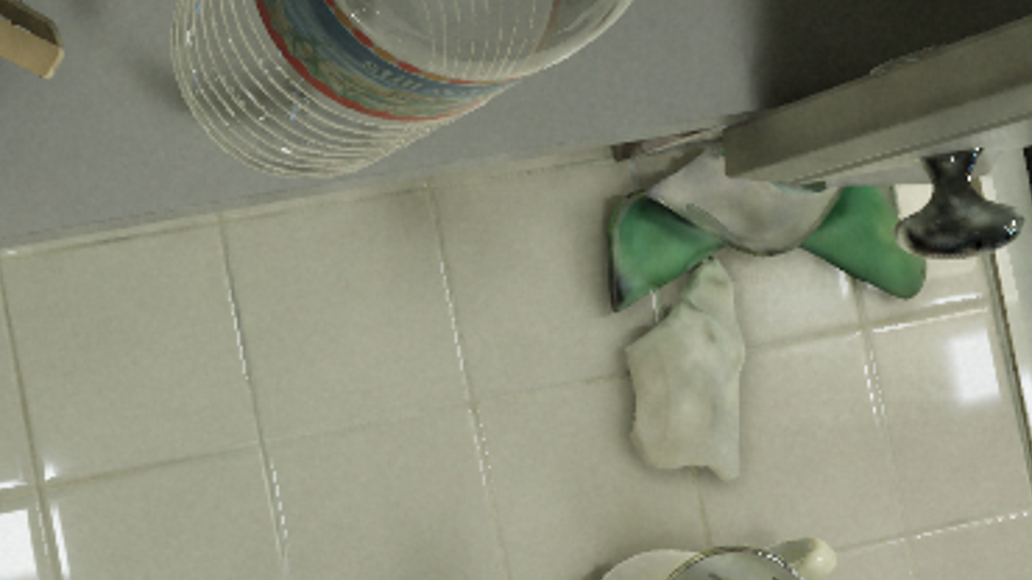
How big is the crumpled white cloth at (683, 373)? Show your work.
Actual span ≈ 9.8 cm
Edge pixels: (679, 468), (688, 279)
Apparent span = √((688 − 679)² + (468 − 279)²) = 189 px
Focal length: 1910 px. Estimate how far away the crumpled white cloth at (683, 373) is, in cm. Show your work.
Depth = focal length × actual span ÷ apparent span = 1910 × 9.8 ÷ 189 = 99.0 cm
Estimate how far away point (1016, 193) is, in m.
1.059
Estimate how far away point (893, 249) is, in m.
1.008
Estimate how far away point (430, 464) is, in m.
0.954
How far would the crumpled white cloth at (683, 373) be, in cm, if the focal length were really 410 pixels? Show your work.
Depth = focal length × actual span ÷ apparent span = 410 × 9.8 ÷ 189 = 21.3 cm
